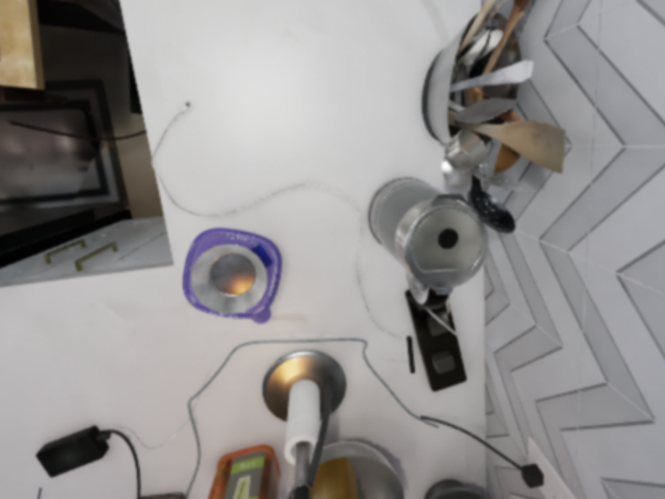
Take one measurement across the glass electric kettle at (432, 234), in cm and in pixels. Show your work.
Actual size ≈ 14.2 cm
Opposite edges: (394, 258), (473, 209)
Size in the image = √((473 - 394)² + (258 - 209)²) = 93 px
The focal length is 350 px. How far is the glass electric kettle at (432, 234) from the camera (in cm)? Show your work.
Distance = focal length · actual size / size in the image = 350 · 14.2 / 93 = 53.4 cm
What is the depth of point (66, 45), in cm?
137.0
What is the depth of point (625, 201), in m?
0.40
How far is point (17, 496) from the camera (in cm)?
74.2
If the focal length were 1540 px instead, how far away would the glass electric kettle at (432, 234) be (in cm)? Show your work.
Distance = focal length · actual size / size in the image = 1540 · 14.2 / 93 = 235.1 cm
